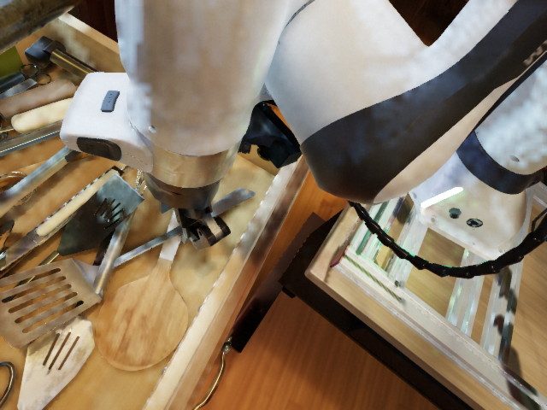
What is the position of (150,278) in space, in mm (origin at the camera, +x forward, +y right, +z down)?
(413, -155, 92)

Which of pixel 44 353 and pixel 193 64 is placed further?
pixel 44 353

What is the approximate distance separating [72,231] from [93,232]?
26 millimetres

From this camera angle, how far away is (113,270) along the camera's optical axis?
1.299 feet

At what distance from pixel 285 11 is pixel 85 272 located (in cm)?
36.1

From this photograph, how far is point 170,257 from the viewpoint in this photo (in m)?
0.43

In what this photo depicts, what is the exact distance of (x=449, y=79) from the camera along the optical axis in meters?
0.15

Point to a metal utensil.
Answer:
(8, 330)

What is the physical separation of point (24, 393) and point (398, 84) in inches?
16.49

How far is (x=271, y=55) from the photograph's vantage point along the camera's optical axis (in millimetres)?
181

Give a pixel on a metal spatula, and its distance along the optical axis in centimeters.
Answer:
(89, 235), 39.9 centimeters

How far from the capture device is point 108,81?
25.0 centimetres

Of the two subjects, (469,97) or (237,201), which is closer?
(469,97)

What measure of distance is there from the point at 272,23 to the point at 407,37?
77 millimetres

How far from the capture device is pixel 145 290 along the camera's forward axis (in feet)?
1.33

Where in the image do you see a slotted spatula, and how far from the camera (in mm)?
[36,378], 328 mm

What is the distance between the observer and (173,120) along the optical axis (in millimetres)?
196

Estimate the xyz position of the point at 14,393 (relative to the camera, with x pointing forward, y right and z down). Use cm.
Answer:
(33.0, -26.1, 19.0)

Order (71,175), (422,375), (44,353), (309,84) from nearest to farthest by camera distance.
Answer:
(309,84) → (44,353) → (71,175) → (422,375)

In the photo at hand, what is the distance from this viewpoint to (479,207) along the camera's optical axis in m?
0.50
